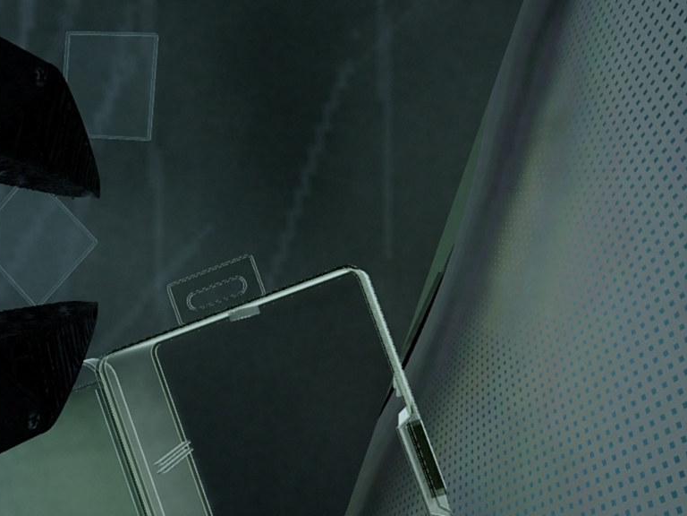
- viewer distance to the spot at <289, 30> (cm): 27.6
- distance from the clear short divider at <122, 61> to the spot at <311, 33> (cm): 9.3
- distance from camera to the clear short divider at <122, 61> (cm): 28.6
